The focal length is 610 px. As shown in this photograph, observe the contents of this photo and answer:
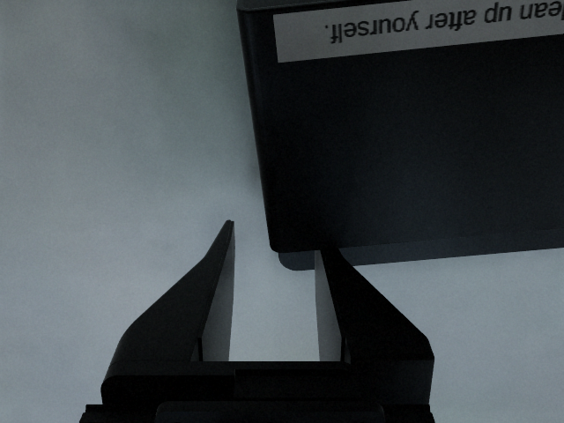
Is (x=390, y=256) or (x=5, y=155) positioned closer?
(x=5, y=155)

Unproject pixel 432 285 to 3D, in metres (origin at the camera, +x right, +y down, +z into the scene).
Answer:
(0.064, 0.031, 0.261)

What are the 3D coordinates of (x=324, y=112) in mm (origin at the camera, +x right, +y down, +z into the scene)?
(11, -27, 165)

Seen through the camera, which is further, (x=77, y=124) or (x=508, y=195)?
(x=77, y=124)

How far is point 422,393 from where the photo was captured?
0.153m

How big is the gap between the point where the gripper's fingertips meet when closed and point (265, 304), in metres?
0.055

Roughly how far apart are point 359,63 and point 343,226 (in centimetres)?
5.3

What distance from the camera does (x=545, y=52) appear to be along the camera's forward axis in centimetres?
15.6

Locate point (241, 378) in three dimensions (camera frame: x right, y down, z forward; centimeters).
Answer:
(-0.9, 3.9, 14.3)

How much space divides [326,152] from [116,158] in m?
0.085

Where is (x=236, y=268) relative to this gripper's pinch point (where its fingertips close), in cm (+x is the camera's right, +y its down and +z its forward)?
(-1.6, 1.5, 3.1)

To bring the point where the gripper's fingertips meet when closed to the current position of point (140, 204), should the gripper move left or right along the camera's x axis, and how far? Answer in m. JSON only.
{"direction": "left", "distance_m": 0.051}

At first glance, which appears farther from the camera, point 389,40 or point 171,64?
point 171,64

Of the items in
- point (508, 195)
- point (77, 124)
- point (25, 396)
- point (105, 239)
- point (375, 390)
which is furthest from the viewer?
point (25, 396)

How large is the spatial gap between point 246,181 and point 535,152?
10.0 cm

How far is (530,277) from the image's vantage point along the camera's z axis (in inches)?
10.22

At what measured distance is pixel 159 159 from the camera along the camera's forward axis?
0.220 m

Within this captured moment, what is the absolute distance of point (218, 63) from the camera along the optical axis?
0.198 m

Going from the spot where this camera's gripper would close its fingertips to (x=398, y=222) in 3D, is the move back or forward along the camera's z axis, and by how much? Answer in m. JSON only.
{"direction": "back", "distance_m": 0.033}

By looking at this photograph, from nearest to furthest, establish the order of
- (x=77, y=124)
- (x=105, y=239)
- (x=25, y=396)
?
(x=77, y=124) → (x=105, y=239) → (x=25, y=396)

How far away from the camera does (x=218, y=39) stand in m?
0.193

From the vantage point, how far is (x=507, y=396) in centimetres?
31.0

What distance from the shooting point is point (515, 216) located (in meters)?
0.188

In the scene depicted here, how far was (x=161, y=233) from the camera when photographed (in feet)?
0.789

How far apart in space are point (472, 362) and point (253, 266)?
0.398 feet

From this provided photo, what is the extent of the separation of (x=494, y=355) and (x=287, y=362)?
0.178m

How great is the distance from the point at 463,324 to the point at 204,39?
6.75 inches
